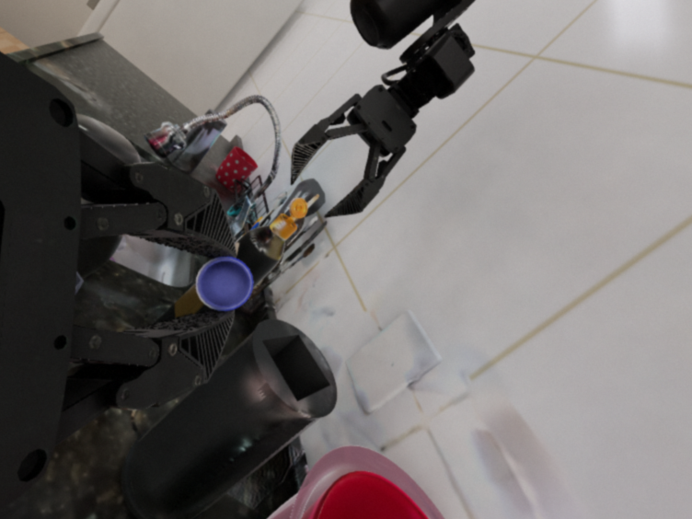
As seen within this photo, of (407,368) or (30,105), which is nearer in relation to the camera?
(30,105)

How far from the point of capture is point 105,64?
101.9 cm

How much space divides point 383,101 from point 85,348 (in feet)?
1.349

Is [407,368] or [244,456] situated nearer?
[244,456]

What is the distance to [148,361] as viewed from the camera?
0.376 ft

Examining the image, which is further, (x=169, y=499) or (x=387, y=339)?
(x=387, y=339)

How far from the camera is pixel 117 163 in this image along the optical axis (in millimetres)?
106

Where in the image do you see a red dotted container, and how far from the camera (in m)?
[236, 161], 1.018 m

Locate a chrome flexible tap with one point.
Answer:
(173, 142)

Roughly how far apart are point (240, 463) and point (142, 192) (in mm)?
267

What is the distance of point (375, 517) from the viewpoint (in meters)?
0.281

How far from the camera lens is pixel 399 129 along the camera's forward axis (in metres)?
0.428

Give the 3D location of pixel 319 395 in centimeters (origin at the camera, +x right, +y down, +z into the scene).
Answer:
(-2.4, 12.3, 30.6)

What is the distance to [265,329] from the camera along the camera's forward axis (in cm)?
31.3

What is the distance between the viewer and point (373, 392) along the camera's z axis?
1.421 ft

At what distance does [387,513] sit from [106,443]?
0.281m

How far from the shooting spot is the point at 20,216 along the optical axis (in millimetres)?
61

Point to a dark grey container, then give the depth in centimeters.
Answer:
[261, 415], 27.2 centimeters

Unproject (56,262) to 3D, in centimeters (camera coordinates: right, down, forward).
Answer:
(-5.8, 0.1, 6.8)

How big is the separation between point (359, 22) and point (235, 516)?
2.009 ft
